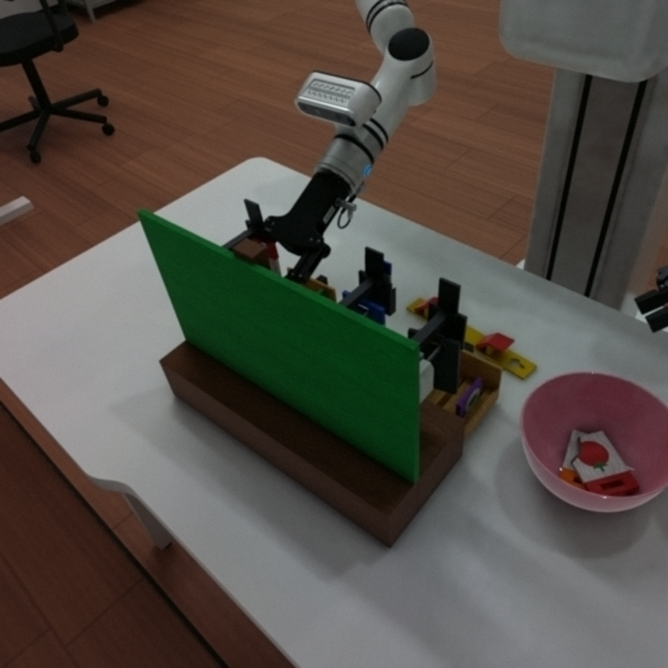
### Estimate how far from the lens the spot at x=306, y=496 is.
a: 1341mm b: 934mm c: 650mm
c: 650mm

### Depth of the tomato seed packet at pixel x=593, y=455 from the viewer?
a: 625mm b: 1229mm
a: 625mm

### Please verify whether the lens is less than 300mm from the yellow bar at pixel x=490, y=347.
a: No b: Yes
a: No

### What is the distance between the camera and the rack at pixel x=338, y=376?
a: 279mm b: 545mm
b: 545mm

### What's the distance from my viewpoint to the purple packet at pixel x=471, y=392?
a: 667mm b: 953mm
a: 667mm

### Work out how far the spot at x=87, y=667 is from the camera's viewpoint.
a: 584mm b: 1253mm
b: 1253mm

